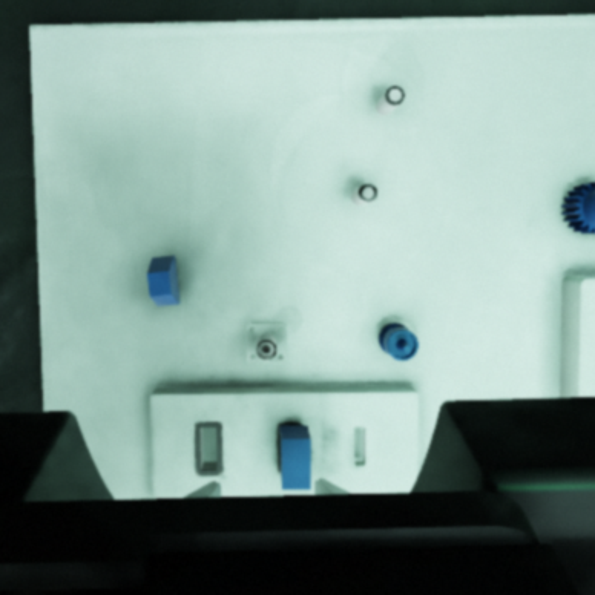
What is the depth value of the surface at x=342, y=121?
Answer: Looks like 221 millimeters.
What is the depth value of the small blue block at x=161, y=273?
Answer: Looks like 199 millimeters.
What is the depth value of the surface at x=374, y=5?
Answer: Looks like 222 millimeters.
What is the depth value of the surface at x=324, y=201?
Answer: Looks like 225 millimeters.
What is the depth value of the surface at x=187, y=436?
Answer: Looks like 225 millimeters.
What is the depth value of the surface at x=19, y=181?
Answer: Looks like 221 millimeters.
